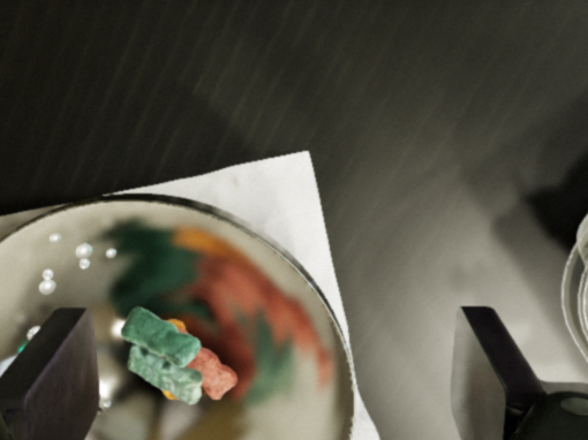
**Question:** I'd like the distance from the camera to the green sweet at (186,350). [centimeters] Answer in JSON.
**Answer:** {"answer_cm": 25.4}

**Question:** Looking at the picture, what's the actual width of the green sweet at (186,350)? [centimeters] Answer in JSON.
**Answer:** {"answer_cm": 1.1}

